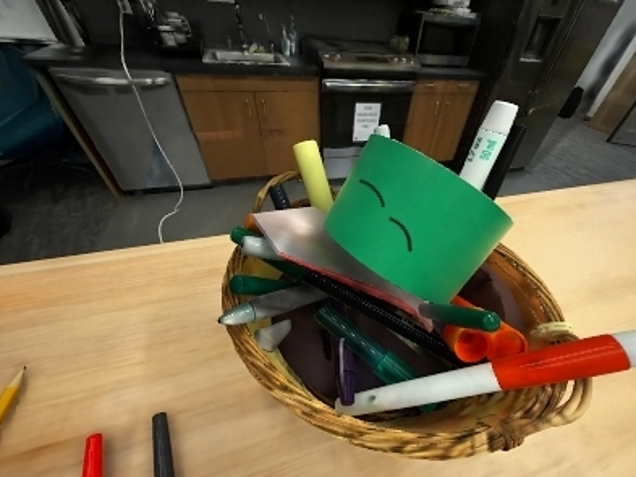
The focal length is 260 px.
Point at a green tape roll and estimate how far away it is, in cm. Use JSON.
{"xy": [407, 191], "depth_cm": 9.9}
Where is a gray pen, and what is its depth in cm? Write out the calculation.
Location: (287, 301)
Endpoints: (218, 321), (317, 289)
Apparent size = sqrt((317 - 218)^2 + (321 - 289)^2) = 104 px
Real size ≈ 4.9 cm
Distance from the camera = focal length * real size / apparent size = 260 * 4.9 / 104 = 12.2 cm
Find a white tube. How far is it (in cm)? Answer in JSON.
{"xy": [479, 157], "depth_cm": 15.0}
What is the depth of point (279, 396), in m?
0.10
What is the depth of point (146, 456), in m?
0.17
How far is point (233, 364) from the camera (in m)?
0.22
